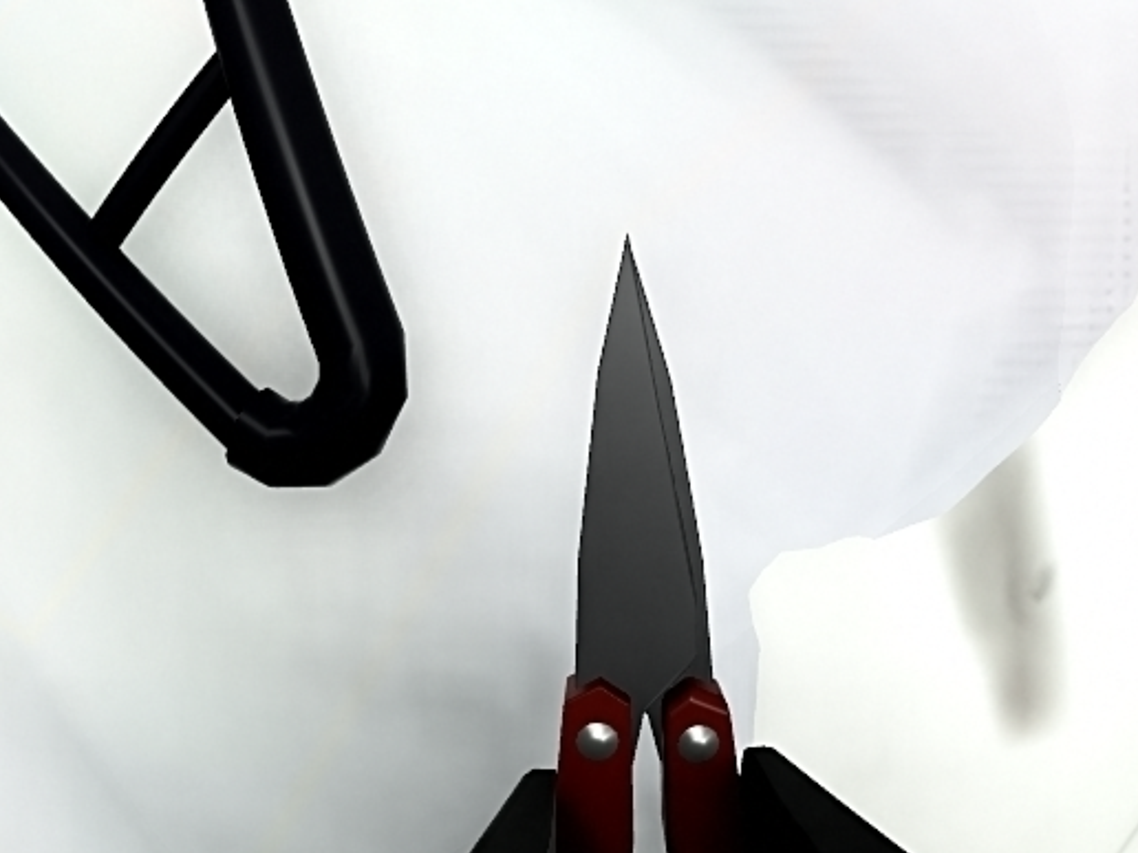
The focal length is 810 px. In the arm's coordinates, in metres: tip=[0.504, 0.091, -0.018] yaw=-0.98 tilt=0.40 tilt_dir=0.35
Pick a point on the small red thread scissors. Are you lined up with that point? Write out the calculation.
Small red thread scissors: pixel (623, 512)
Going straight down, the gripper lands at: (588, 677)
Gap right in the image ≈ -0.005 m (measured parallel to the ground, though from here the point appears right of the landing spot)
Gap up in the image ≈ 0.032 m
Image right, in the arm's axes = (cos(yaw), sin(yaw)) = (cos(-0.98), sin(-0.98)) = (0.557, -0.830)
Image up, in the arm's axes = (-sin(yaw), cos(yaw)) = (0.830, 0.557)
Move = gap right × image right + gap up × image up = -0.005 × (0.557, -0.830) + 0.032 × (0.830, 0.557) = (0.024, 0.022) m
Target = tip + move = (0.504, 0.091) + (0.024, 0.022) = (0.528, 0.113) m
Length of the move = √(0.024² + 0.022²) = 0.033 m
Lined up (within 0.02 m)? 0.033 ≥ 0.02, so no
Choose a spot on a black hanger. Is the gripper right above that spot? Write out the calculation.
Black hanger: pixel (323, 430)
Going straight down, the gripper lands at: (588, 677)
Gap right in the image ≈ -0.041 m
Gap up in the image ≈ 0.042 m
Image right, in the arm's axes = (cos(yaw), sin(yaw)) = (cos(-0.98), sin(-0.98)) = (0.557, -0.830)
Image up, in the arm's axes = (-sin(yaw), cos(yaw)) = (0.830, 0.557)
Move = gap right × image right + gap up × image up = -0.041 × (0.557, -0.830) + 0.042 × (0.830, 0.557) = (0.012, 0.057) m
Target = tip + move = (0.504, 0.091) + (0.012, 0.057) = (0.516, 0.148) m
Length of the move = √(0.012² + 0.057²) = 0.058 m
Lined up (within 0.02 m)? 0.058 ≥ 0.02, so no
